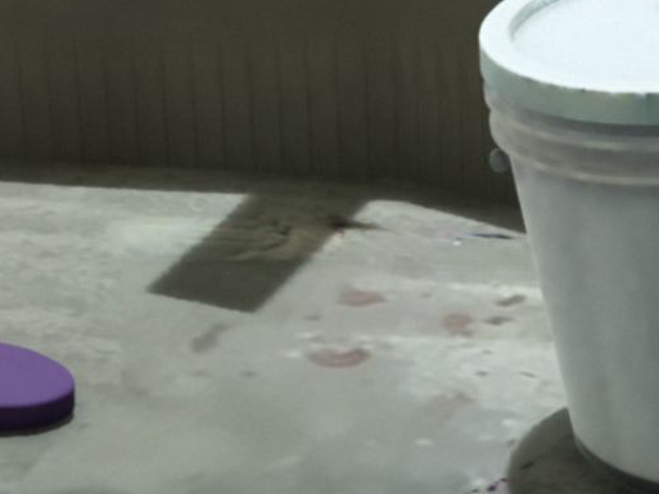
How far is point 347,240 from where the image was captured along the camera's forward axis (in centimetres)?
204.4

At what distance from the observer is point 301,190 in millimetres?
2096

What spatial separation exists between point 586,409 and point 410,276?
0.211m

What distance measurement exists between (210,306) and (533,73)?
0.287 m

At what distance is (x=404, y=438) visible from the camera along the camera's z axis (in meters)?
1.858

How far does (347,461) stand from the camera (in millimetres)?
1837

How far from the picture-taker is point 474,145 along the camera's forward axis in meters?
2.080

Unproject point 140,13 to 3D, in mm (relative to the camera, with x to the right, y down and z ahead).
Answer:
(-90, -111, 2083)

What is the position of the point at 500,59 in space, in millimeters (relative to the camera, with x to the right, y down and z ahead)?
(69, -76, 1761)

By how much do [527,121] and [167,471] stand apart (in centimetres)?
21.7

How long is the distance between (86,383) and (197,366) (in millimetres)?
51

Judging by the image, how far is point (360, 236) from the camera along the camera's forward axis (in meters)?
2.048

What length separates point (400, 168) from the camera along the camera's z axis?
6.924ft

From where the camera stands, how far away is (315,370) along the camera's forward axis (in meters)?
1.917

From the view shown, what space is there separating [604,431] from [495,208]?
0.288 meters

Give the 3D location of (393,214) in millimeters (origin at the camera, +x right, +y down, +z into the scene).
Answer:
(30, -15, 2072)

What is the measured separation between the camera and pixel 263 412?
1.878 metres

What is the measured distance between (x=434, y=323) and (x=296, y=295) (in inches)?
2.69
